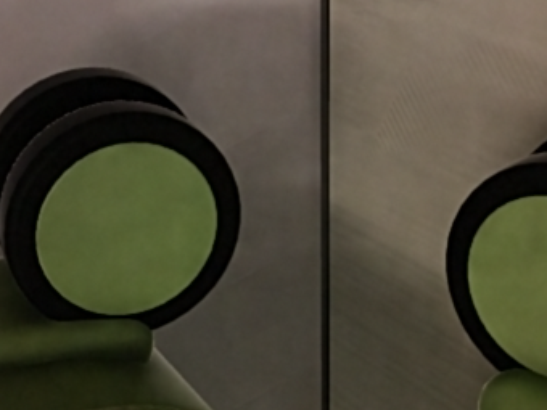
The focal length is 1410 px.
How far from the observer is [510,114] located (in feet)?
1.202

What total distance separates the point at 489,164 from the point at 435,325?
0.198ft

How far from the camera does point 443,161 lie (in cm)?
39.5

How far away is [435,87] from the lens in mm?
390

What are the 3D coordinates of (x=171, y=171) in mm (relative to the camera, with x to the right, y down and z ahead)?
(-24, -8, 329)

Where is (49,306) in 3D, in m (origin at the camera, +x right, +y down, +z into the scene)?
(-0.052, 0.024, 0.330)

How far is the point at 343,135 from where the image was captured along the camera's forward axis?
0.433 meters

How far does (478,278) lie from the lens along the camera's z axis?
1.033 ft

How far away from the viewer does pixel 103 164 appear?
1.057 feet

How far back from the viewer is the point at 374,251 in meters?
0.433

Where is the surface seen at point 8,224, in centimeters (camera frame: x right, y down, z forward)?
(-6.0, 0.4, 32.1)

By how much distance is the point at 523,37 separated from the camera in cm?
35.6

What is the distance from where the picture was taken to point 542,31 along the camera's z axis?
0.350 meters
